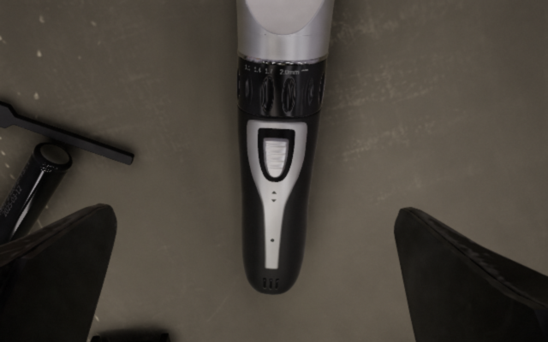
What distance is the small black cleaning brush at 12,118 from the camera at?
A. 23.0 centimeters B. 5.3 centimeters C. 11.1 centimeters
A.
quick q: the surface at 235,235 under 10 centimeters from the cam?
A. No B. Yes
A.
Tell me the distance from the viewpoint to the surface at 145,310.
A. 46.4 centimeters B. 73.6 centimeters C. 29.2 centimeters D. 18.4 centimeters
C.
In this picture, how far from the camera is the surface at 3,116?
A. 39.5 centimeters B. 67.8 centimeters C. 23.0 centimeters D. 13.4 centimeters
C.
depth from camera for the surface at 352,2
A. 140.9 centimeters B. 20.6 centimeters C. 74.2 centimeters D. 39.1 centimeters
B.
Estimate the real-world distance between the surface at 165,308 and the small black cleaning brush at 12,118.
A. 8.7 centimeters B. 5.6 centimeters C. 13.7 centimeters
C.
